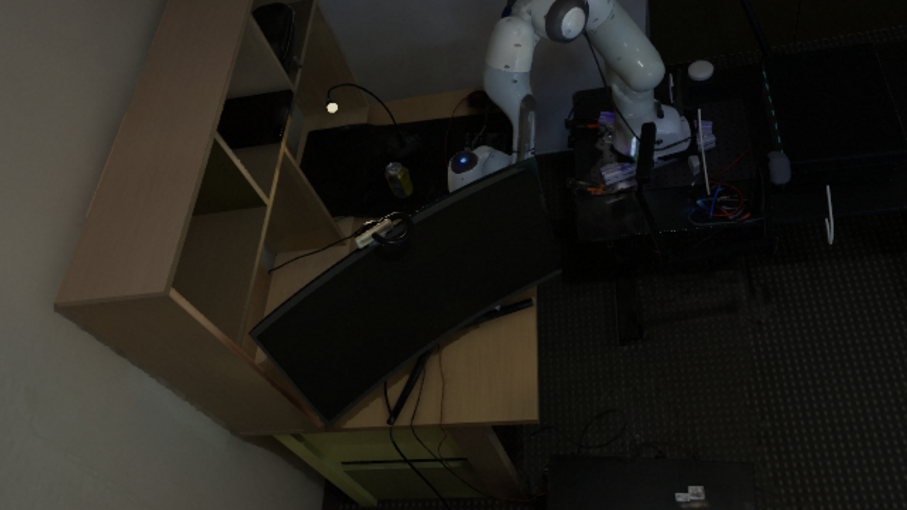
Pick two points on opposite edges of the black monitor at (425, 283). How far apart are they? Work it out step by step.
True size ≈ 73.0 cm
Opposite edges: (298, 392), (540, 186)
Size in the image = sqrt((540 - 298)^2 + (392 - 186)^2) = 318 px
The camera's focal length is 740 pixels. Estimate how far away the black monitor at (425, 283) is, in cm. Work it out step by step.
Distance from the camera = focal length * true size / size in the image = 740 * 73.0 / 318 = 169.9 cm
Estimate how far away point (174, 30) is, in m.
1.845
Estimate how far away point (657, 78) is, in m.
1.849
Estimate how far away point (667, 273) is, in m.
2.832
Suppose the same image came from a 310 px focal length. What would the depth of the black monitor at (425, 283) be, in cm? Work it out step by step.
Distance from the camera = focal length * true size / size in the image = 310 * 73.0 / 318 = 71.2 cm
